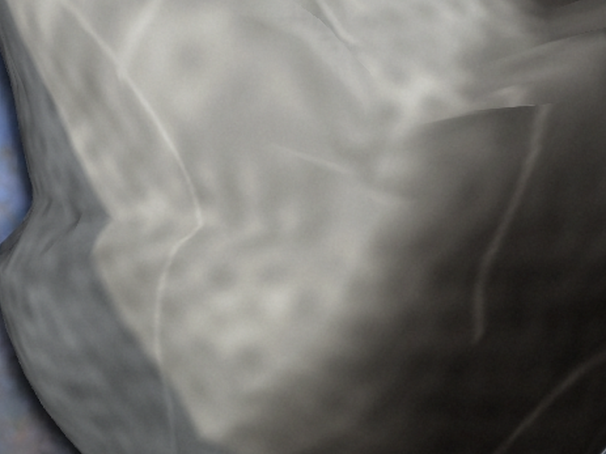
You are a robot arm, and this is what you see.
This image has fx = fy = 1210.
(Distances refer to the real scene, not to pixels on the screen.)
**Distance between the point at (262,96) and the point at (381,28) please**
0.011 m

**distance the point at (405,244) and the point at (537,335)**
0.013 m

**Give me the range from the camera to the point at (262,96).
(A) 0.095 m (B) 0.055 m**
A

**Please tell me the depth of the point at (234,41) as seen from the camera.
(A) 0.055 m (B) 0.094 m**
B

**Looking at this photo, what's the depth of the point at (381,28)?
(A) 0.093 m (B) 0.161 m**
A

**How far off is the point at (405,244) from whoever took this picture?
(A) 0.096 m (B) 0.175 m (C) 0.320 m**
A

